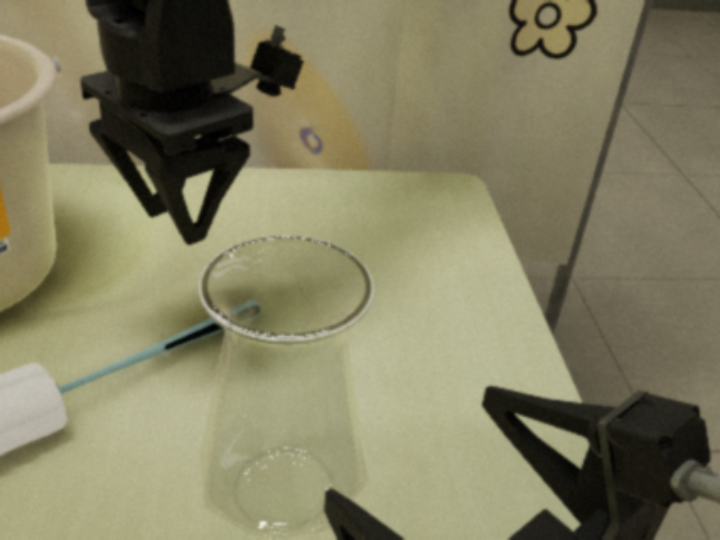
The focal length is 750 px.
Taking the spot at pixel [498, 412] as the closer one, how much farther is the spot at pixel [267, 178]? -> 45.8 centimeters.
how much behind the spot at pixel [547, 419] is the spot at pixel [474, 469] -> 17.4 centimeters.
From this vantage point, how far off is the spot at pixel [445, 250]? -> 74.3 centimeters.
